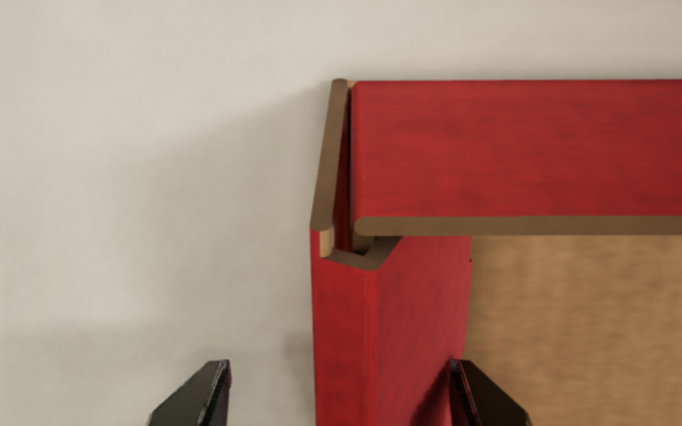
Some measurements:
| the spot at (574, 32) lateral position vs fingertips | right by 3.7 cm |
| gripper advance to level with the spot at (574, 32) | 2.4 cm |
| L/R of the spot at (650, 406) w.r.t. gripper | right |
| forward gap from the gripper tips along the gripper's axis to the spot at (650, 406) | 1.2 cm |
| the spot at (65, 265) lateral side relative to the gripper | left |
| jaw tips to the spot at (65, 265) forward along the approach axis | 1.9 cm |
